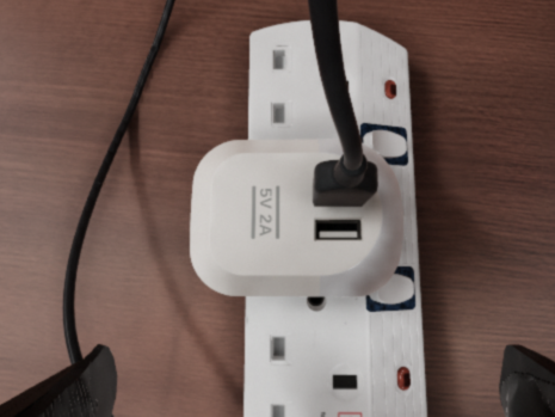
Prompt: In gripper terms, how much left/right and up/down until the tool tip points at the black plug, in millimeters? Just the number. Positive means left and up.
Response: (-8, +40)

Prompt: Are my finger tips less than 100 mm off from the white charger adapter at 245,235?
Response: yes

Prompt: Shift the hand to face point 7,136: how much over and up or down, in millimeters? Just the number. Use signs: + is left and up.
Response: (+133, +30)

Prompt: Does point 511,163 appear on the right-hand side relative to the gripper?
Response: yes

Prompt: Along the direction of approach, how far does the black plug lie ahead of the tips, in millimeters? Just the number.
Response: 11

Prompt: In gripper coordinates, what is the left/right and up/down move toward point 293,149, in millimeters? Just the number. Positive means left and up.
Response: (+2, +40)

